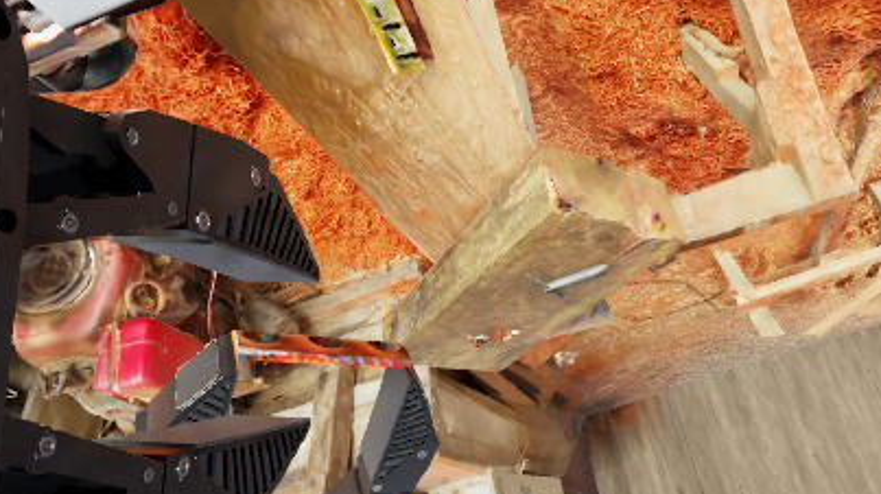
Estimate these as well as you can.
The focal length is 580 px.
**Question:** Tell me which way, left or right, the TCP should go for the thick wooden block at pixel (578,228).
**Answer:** right

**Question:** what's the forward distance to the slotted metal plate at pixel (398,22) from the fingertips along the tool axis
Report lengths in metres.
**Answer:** about 0.180 metres

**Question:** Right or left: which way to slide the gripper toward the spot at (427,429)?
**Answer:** right

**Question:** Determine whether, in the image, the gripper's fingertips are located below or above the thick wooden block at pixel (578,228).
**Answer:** below

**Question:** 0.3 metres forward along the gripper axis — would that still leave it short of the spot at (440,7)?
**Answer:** nope

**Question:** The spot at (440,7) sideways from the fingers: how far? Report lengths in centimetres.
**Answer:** right 2.3 centimetres

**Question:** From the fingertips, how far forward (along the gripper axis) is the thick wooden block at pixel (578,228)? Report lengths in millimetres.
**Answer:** about 344 millimetres

